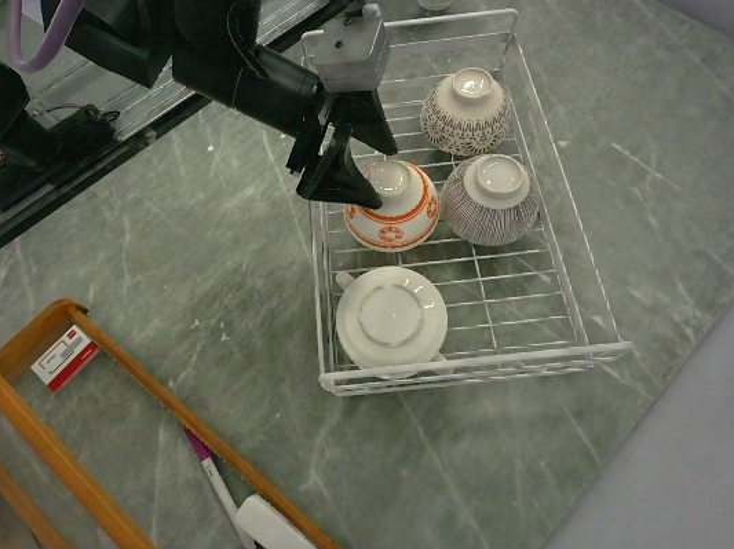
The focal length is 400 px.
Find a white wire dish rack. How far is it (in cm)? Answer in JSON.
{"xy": [613, 348], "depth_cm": 30.8}
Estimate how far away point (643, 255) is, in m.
0.487
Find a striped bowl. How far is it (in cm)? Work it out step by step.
Location: (496, 190)
Edges: (439, 200), (539, 200)
Apparent size = 539 - 439 = 100 px
True size ~ 10.9 cm
Depth = focal length * true size / apparent size = 400 * 10.9 / 100 = 43.6 cm
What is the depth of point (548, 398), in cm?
43.3
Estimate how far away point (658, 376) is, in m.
0.435
